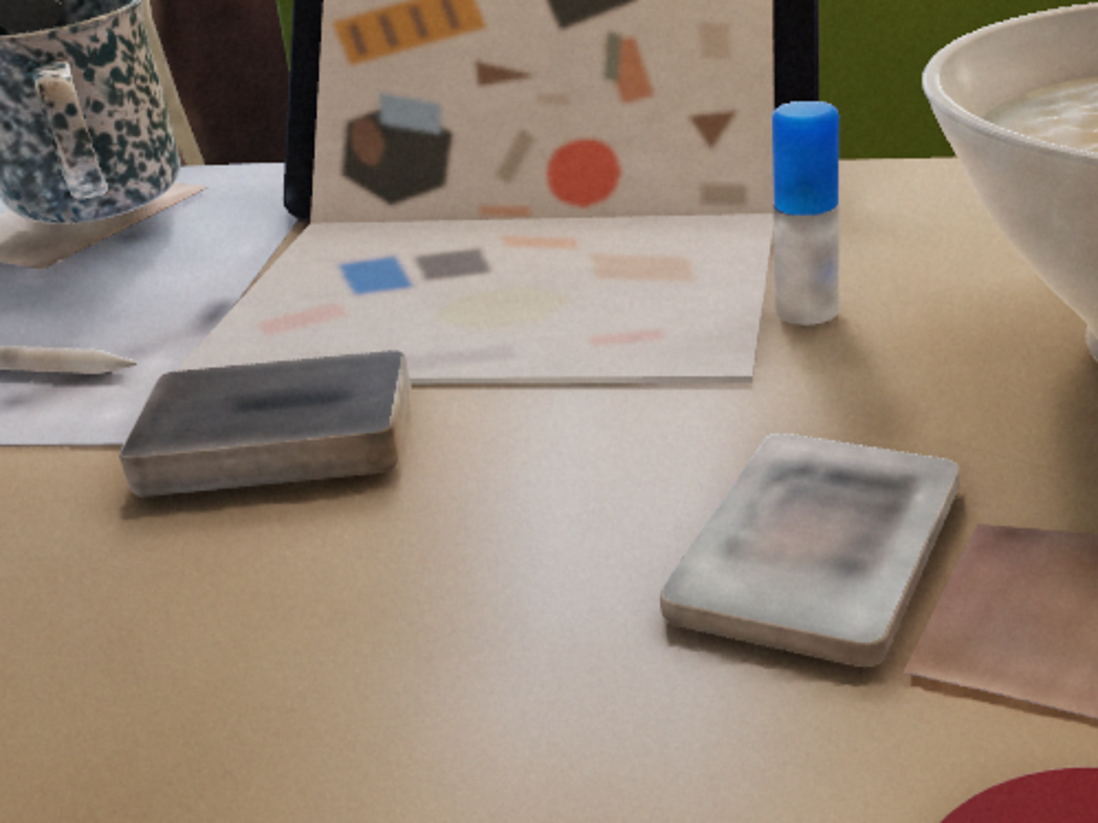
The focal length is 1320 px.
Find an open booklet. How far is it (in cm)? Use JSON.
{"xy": [542, 60], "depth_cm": 61.4}
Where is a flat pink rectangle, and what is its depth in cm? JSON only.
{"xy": [997, 604], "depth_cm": 34.9}
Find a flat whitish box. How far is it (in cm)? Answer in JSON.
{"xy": [863, 549], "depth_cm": 36.3}
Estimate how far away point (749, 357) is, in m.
0.477
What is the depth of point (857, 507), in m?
0.380
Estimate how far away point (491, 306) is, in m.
0.526
